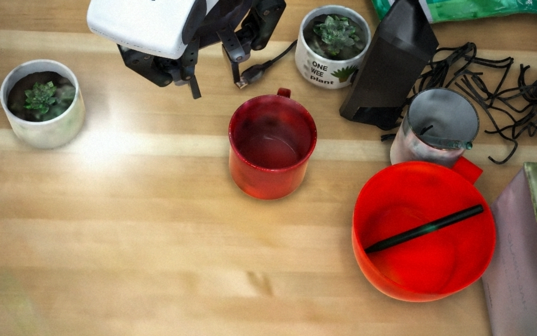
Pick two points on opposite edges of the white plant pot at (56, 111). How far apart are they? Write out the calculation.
Actual size ~ 9.5 cm
Edge pixels: (29, 61), (57, 146)
Apparent size = sqrt((57 - 29)**2 + (146 - 61)**2) = 89 px
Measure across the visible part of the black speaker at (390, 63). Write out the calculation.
Actual size ~ 6.1 cm
Edge pixels: (366, 50), (417, 78)
Apparent size = sqrt((417 - 366)**2 + (78 - 50)**2) = 58 px
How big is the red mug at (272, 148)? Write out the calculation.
Actual size ~ 11.0 cm
Edge pixels: (271, 94), (274, 199)
Apparent size = sqrt((274 - 271)**2 + (199 - 94)**2) = 105 px
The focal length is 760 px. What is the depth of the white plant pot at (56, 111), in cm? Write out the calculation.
Distance from the camera = focal length * actual size / apparent size = 760 * 9.5 / 89 = 81.1 cm
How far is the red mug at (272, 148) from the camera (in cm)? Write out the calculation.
Distance from the camera = focal length * actual size / apparent size = 760 * 11.0 / 105 = 79.6 cm
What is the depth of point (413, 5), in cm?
72.8
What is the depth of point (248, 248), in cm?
78.2
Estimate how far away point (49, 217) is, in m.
0.781
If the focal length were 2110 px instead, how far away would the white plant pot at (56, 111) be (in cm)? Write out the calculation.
Distance from the camera = focal length * actual size / apparent size = 2110 * 9.5 / 89 = 225.2 cm
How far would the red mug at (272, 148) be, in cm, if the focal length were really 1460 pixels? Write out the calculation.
Distance from the camera = focal length * actual size / apparent size = 1460 * 11.0 / 105 = 153.0 cm
